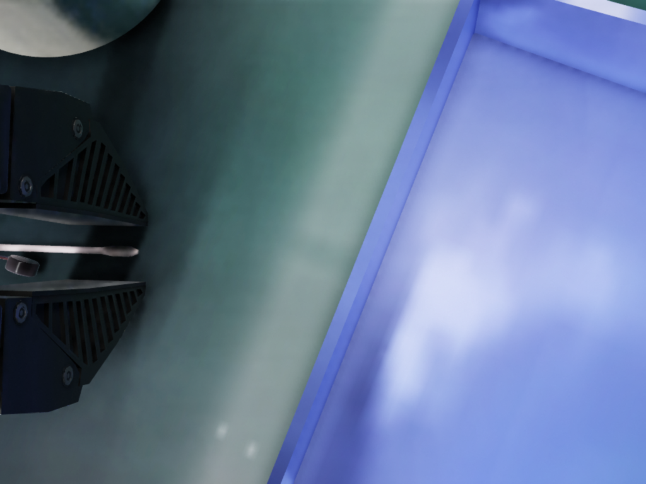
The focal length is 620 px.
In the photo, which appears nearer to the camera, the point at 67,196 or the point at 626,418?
the point at 67,196

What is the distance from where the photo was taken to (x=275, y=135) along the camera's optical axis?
0.201m

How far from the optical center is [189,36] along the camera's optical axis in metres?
0.205

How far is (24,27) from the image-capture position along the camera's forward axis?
177 millimetres

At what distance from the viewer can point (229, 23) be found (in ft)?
0.669

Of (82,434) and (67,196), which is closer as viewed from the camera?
(67,196)

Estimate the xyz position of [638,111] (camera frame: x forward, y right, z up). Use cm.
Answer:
(18.9, 9.5, 3.9)

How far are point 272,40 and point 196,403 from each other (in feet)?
0.394

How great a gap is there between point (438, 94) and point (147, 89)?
0.096 meters

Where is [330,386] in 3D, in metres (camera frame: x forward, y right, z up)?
(0.192, 0.002, -0.045)

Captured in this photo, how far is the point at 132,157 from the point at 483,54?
0.117 metres

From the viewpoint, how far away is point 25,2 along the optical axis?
164mm

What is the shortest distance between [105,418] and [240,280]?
2.49 inches

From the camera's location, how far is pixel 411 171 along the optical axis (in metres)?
0.181

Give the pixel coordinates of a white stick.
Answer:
(127,251)

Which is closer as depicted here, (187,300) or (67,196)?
(67,196)

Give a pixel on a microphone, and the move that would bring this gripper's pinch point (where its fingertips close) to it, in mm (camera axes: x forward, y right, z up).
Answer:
(18, 265), offset (-6, -25, -4)

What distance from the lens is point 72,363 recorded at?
0.159 metres

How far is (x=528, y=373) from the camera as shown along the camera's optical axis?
0.623 feet
